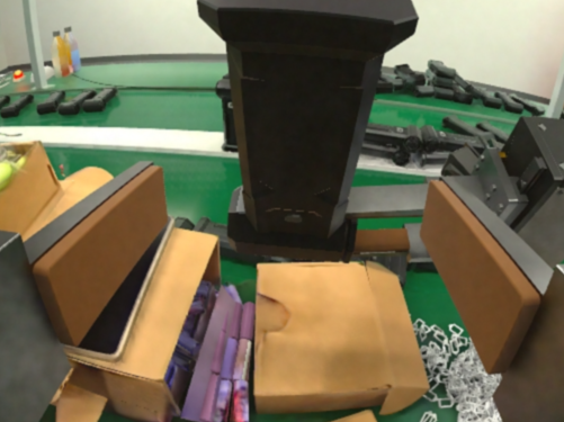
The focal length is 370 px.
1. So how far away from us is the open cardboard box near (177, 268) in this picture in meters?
0.318 meters
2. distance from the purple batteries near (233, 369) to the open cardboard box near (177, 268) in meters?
0.116 meters
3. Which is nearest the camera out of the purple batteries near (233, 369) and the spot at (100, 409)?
the spot at (100, 409)
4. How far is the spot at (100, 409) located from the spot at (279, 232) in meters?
0.248 meters
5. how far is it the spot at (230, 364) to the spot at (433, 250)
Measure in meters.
0.319 meters
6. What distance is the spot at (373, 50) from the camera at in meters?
0.091 meters
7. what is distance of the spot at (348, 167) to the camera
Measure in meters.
0.142 meters
